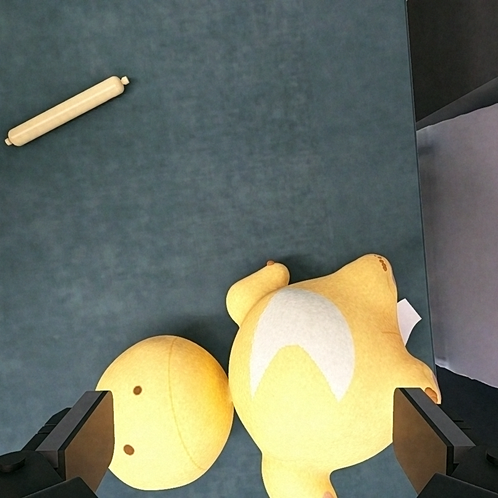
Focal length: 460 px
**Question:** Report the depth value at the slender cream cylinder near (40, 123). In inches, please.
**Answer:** Its depth is about 12.7 inches.

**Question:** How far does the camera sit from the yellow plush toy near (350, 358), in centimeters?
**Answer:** Approximately 23.7 centimeters.

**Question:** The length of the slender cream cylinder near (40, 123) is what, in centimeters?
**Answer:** It measures roughly 9.8 centimeters.

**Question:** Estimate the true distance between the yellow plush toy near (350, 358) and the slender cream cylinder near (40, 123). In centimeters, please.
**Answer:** Around 25.8 centimeters.

